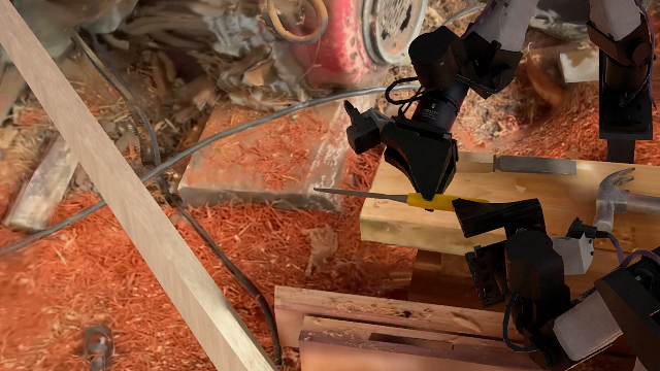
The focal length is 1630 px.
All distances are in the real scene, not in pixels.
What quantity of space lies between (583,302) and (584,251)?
0.762ft

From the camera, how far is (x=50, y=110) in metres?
1.651

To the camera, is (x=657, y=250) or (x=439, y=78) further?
(x=439, y=78)

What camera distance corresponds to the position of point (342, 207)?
269.7 centimetres

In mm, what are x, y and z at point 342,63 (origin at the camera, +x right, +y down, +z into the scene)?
(22, -205, 2729)

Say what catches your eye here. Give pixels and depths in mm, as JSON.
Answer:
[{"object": "grey cable", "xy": [258, 121], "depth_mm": 2807}, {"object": "pale wooden post", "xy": [168, 268], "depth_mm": 1756}, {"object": "yellow handled chisel", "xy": [409, 200], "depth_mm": 2183}, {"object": "wide wooden handled chisel", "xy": [464, 165], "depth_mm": 2418}, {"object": "thin curved cable", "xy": [183, 212], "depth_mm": 2750}]

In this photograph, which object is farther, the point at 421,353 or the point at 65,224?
the point at 65,224

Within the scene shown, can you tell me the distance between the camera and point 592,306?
1785 millimetres

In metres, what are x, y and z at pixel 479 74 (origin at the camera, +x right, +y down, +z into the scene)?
(0.208, -0.155, 2.270)

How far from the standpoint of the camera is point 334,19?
2.681 m

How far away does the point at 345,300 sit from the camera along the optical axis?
2.299 metres

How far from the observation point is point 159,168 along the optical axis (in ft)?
9.150

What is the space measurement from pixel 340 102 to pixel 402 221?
526 mm

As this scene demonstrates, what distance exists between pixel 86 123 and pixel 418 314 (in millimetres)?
734

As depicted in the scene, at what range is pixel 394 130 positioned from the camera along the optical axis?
2.213 meters

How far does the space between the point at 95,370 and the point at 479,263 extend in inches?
30.74

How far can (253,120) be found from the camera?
110.57 inches

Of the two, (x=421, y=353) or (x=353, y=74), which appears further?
(x=353, y=74)
